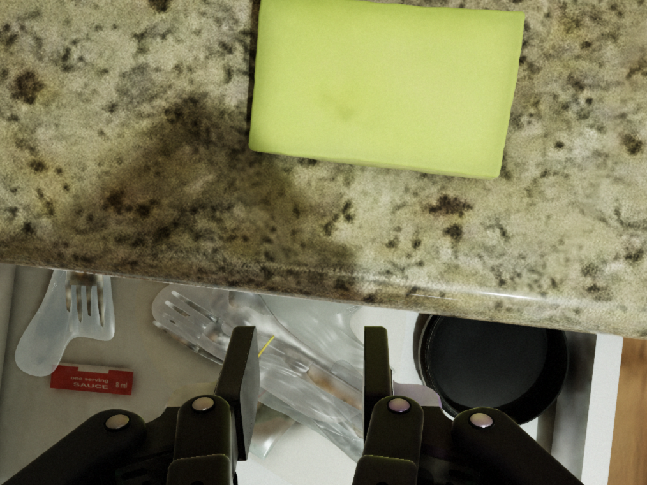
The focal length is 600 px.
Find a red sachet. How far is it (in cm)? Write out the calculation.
Pixel: (116, 383)
Opposite edges: (51, 374), (132, 382)
Size in pixels = √((132 - 51)² + (382 - 374)²) = 81 px
Actual size ≈ 5.6 cm
Depth = focal length × actual size / size in pixels = 600 × 5.6 / 81 = 41.5 cm
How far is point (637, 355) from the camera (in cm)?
113.2
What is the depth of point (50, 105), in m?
0.289
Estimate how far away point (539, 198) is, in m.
0.287
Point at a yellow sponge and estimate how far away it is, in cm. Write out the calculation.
Pixel: (448, 96)
Opposite edges: (254, 76), (513, 96)
Size in pixels = √((513 - 254)² + (96 - 76)²) = 260 px
Actual size ≈ 11.4 cm
Depth = focal length × actual size / size in pixels = 600 × 11.4 / 260 = 26.3 cm
